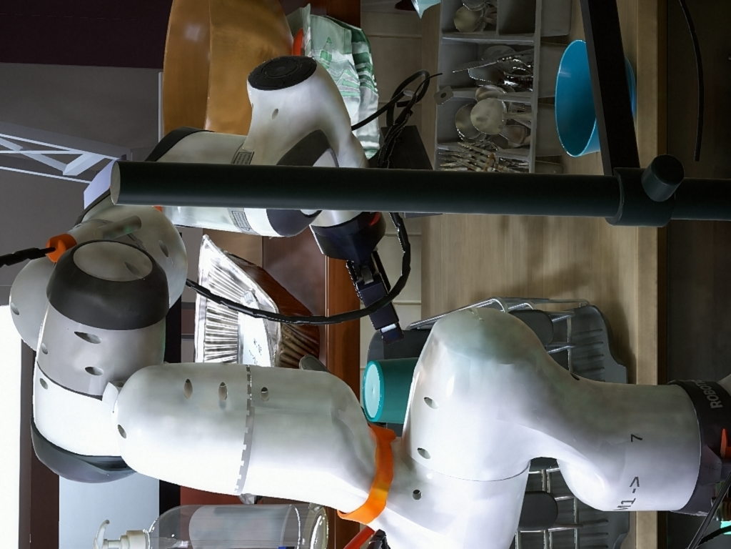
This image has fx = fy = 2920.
Input: Is the spot at pixel column 714, row 20 nearer to the camera than the spot at pixel column 670, row 187, or the other way round?
Output: the spot at pixel column 670, row 187
Input: I need to know which is nearer the camera, the fork at pixel column 493, row 164 or the spot at pixel column 624, row 420.
Output: the spot at pixel column 624, row 420
Input: From where this photo was taken, how far away is the spot at pixel column 714, row 140 (metres)?
Output: 3.00 m
Input: closer to camera: the spot at pixel column 93, row 259 or the spot at pixel column 262, row 273?
Output: the spot at pixel column 93, row 259
